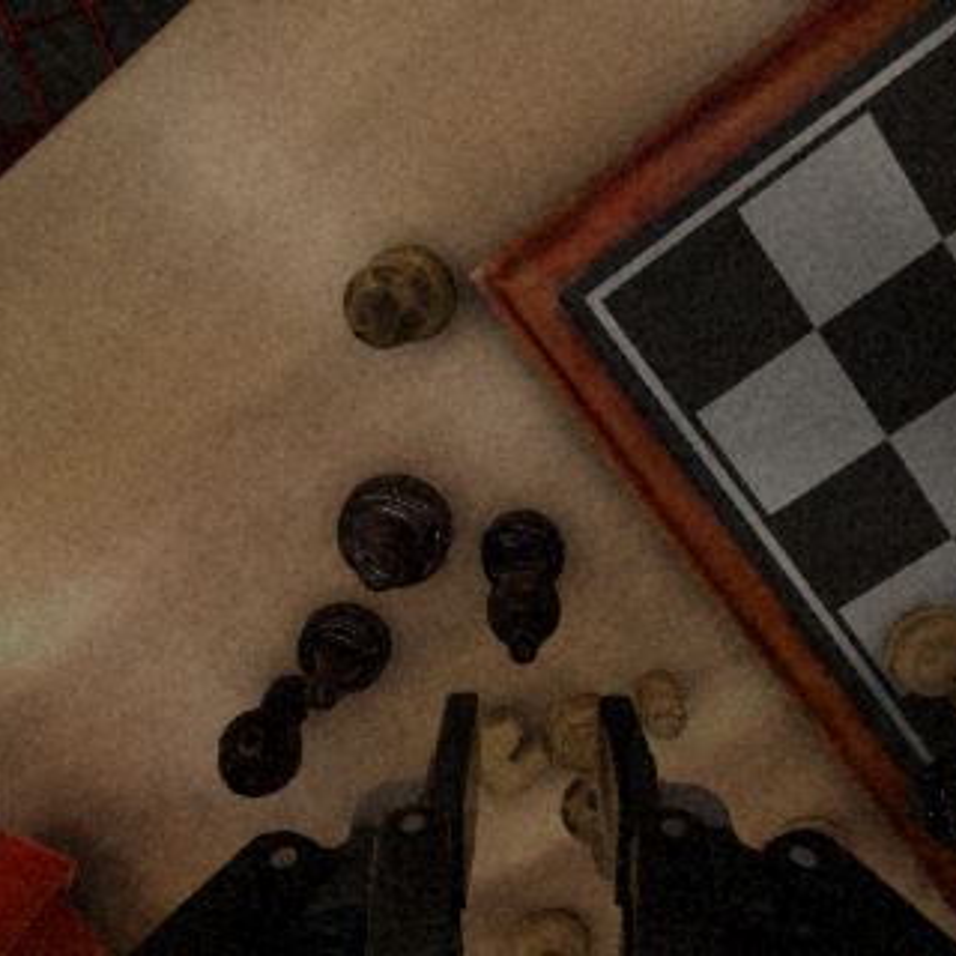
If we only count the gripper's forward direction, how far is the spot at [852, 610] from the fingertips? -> 79mm
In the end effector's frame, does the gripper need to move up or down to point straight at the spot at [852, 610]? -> Down
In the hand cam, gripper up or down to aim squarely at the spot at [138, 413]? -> Up
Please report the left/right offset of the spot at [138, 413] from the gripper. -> Left: 122mm
